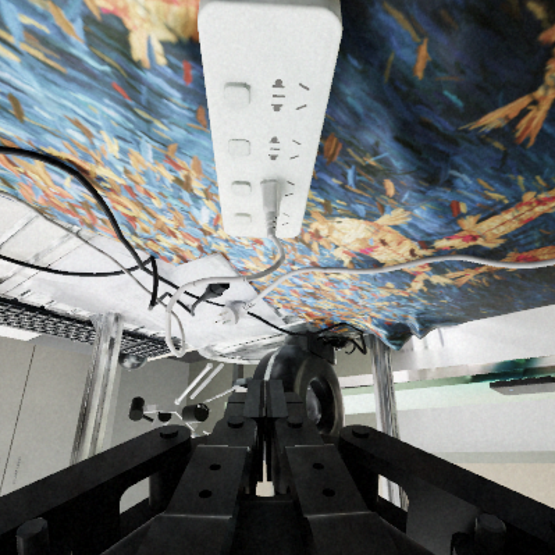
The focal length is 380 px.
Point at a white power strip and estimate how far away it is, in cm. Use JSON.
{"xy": [266, 89], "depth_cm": 22.3}
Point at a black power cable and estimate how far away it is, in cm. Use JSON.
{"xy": [155, 273], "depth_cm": 44.2}
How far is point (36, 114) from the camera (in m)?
0.27
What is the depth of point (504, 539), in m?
0.07
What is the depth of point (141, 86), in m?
0.25
